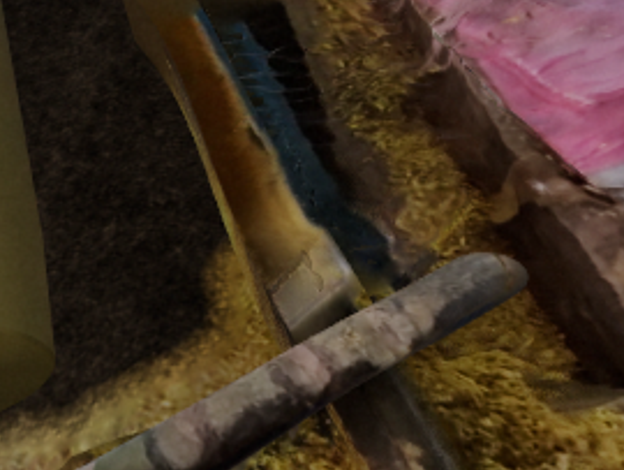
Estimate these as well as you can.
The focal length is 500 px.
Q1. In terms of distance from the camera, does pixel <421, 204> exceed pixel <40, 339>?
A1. Yes.

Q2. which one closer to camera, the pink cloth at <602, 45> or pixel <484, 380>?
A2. Pixel <484, 380>.

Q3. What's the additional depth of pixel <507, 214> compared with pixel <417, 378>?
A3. 13 centimeters.

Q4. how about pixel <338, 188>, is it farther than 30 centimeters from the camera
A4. Yes.

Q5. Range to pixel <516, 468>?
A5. 31 centimeters.

